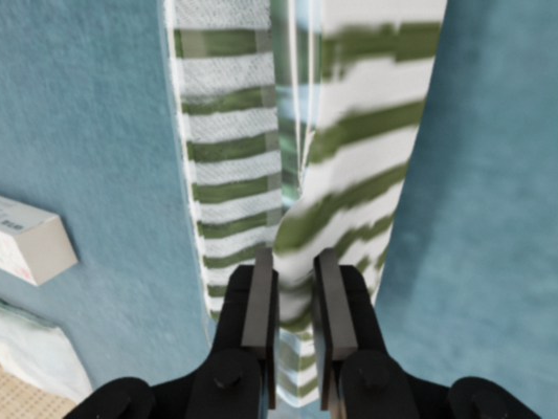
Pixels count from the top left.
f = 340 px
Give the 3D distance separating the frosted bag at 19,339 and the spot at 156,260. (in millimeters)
398 mm
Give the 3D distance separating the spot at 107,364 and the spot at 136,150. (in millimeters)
374 mm
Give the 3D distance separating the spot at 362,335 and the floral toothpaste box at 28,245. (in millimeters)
355 mm
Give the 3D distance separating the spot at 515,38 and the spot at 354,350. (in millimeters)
122 mm
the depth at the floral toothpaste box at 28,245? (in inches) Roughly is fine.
13 in
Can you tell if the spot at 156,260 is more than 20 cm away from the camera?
yep
